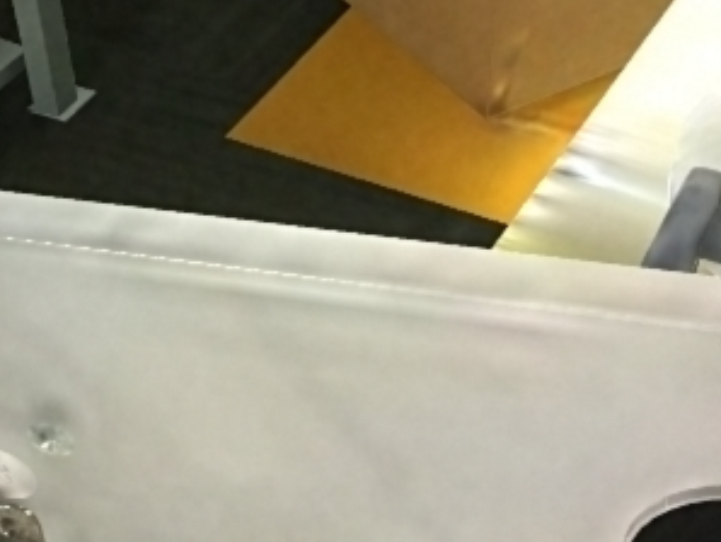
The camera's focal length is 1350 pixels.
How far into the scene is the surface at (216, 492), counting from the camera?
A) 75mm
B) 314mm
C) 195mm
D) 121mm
C
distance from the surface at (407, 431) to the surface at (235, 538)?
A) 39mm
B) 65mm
A
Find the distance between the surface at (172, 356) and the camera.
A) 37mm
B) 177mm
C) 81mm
B
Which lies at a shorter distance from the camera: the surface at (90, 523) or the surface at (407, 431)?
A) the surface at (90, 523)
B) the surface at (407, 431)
B
